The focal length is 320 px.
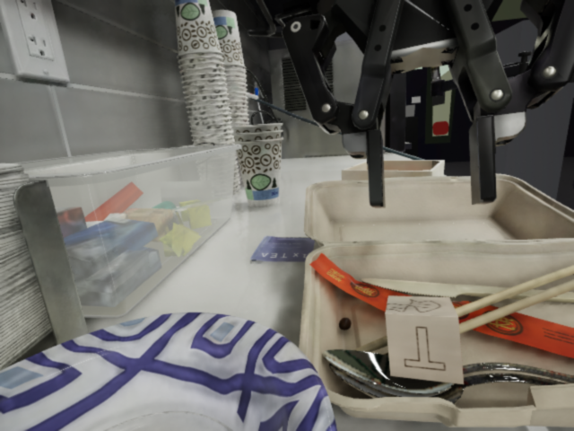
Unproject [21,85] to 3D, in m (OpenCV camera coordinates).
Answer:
(-0.300, -0.147, 0.358)

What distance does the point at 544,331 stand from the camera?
0.579 ft

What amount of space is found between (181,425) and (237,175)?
1.893 feet

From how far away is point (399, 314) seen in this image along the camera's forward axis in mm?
142

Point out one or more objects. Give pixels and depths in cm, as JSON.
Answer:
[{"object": "letter block", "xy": [434, 353], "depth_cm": 13.8}, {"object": "orange chopstick sleeve", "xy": [545, 329], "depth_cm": 17.8}, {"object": "wooden chopstick", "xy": [549, 293], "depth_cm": 18.8}]

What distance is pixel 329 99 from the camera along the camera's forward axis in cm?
15.9

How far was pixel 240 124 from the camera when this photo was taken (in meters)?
0.739

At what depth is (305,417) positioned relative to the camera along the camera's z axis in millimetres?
102

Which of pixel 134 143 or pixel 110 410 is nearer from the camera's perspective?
pixel 110 410

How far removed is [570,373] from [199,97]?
62.8 cm

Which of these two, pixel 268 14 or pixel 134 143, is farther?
pixel 134 143

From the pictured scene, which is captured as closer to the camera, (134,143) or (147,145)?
(134,143)

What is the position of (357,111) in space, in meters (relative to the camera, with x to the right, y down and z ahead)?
(0.034, -0.050, 0.154)

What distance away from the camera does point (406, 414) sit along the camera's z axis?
0.129 meters

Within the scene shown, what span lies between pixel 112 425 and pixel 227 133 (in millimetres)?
570

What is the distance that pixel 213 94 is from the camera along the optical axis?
61.0cm

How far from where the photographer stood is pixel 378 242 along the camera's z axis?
0.248m

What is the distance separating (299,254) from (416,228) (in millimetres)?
139
